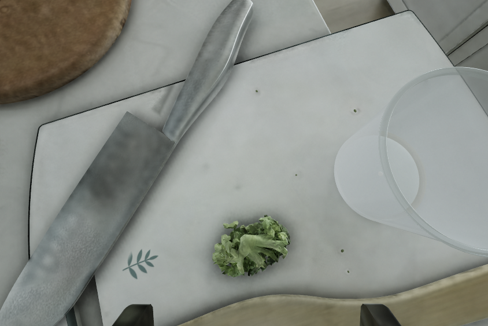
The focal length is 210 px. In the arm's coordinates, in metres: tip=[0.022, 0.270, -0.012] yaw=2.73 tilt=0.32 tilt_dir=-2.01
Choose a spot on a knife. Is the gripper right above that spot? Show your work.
Knife: at (108, 210)
Spot straight below the gripper: (258, 267)
Error right in the picture ≈ -0.090 m
Error up in the picture ≈ 0.033 m
Picture right, in the arm's axes = (cos(yaw), sin(yaw)) = (cos(2.73), sin(2.73)) = (-0.916, 0.400)
Picture up, in the arm's axes = (-sin(yaw), cos(yaw)) = (-0.400, -0.916)
Move = error right × picture right + error up × picture up = -0.090 × (-0.916, 0.400) + 0.033 × (-0.400, -0.916) = (0.069, -0.066) m
Goal = tip + move = (0.022, 0.270) + (0.069, -0.066) = (0.091, 0.204) m
Distance to move = √(0.069² + (-0.066)²) = 0.095 m
Lined up (within 0.02 m)? 0.095 ≥ 0.02, so no
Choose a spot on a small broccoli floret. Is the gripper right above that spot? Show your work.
Small broccoli floret: at (261, 239)
Spot straight below the gripper: (258, 267)
Error right in the picture ≈ 0.002 m
Error up in the picture ≈ 0.020 m
Picture right, in the arm's axes = (cos(yaw), sin(yaw)) = (cos(2.73), sin(2.73)) = (-0.916, 0.400)
Picture up, in the arm's axes = (-sin(yaw), cos(yaw)) = (-0.400, -0.916)
Move = error right × picture right + error up × picture up = 0.002 × (-0.916, 0.400) + 0.020 × (-0.400, -0.916) = (-0.010, -0.018) m
Goal = tip + move = (0.022, 0.270) + (-0.010, -0.018) = (0.012, 0.252) m
Distance to move = √((-0.010)² + (-0.018)²) = 0.021 m
Lined up (within 0.02 m)? 0.021 ≥ 0.02, so no
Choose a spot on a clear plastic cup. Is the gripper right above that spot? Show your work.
Clear plastic cup: at (444, 183)
Spot straight below the gripper: (258, 267)
Error right in the picture ≈ 0.108 m
Error up in the picture ≈ 0.048 m
Picture right, in the arm's axes = (cos(yaw), sin(yaw)) = (cos(2.73), sin(2.73)) = (-0.916, 0.400)
Picture up, in the arm's axes = (-sin(yaw), cos(yaw)) = (-0.400, -0.916)
Move = error right × picture right + error up × picture up = 0.108 × (-0.916, 0.400) + 0.048 × (-0.400, -0.916) = (-0.118, -0.001) m
Goal = tip + move = (0.022, 0.270) + (-0.118, -0.001) = (-0.096, 0.269) m
Distance to move = √((-0.118)² + (-0.001)²) = 0.118 m
Lined up (within 0.02 m)? 0.118 ≥ 0.02, so no
